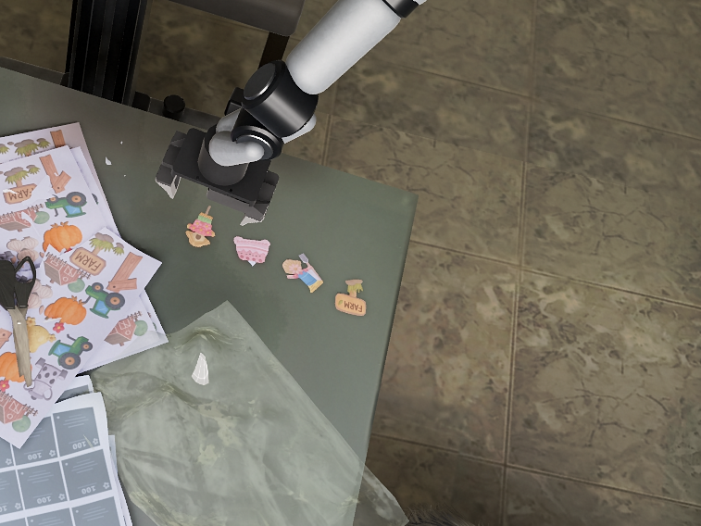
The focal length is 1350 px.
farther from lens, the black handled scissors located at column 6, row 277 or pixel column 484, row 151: pixel column 484, row 151
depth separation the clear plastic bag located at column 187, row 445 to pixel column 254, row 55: 1.3 m
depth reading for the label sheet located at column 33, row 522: 1.5 m
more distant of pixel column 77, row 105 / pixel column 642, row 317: pixel column 642, row 317
